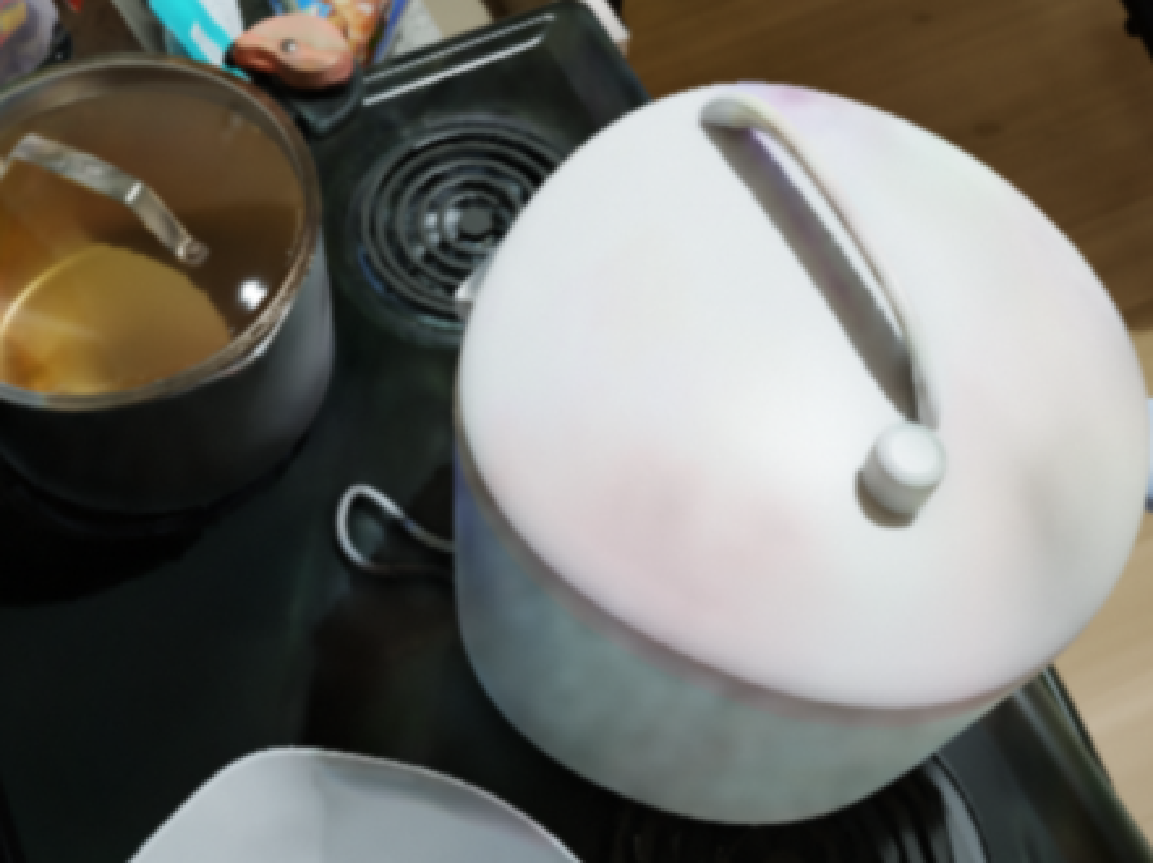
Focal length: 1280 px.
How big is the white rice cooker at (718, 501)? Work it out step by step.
Real size ~ 31.6 cm
Endpoints: (504, 716), (1024, 196)
Apparent size = sqrt((1024 - 504)**2 + (716 - 196)**2) = 735 px
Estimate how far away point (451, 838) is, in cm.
57.6
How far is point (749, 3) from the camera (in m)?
2.10
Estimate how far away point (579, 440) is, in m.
0.48
